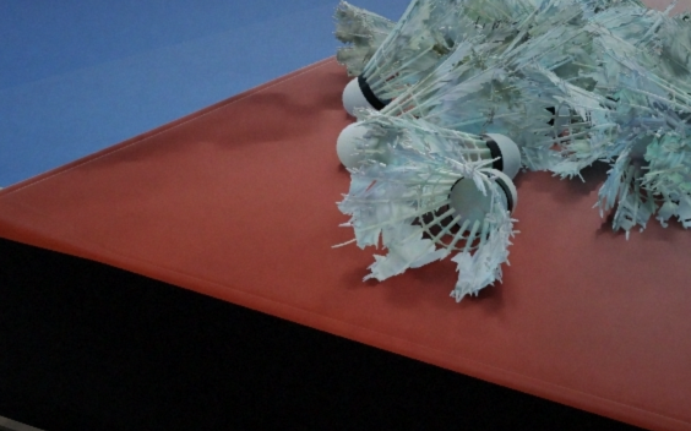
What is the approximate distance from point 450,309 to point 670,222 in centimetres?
12.2

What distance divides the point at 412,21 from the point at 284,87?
0.466ft

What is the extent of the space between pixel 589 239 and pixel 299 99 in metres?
0.25

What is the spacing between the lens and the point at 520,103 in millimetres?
359

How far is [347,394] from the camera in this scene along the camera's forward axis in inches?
9.96

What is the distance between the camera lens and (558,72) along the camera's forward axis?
0.43 metres

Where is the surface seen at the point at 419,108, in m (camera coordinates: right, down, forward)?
(0.036, -0.053, 0.371)

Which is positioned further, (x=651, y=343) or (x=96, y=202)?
(x=96, y=202)

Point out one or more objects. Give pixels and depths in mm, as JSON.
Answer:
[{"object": "white shuttlecock", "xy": [362, 39], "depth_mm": 569}]

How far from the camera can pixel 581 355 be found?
237 mm

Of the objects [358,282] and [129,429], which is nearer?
[358,282]

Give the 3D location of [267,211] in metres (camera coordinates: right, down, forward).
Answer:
(-0.036, -0.002, 0.341)

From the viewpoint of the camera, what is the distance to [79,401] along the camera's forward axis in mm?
343

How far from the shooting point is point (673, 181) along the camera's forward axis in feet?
1.15

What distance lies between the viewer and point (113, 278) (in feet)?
0.98

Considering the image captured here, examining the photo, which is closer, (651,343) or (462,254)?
(651,343)

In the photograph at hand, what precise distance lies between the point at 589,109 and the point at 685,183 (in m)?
0.06

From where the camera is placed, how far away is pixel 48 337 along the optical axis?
0.34 m
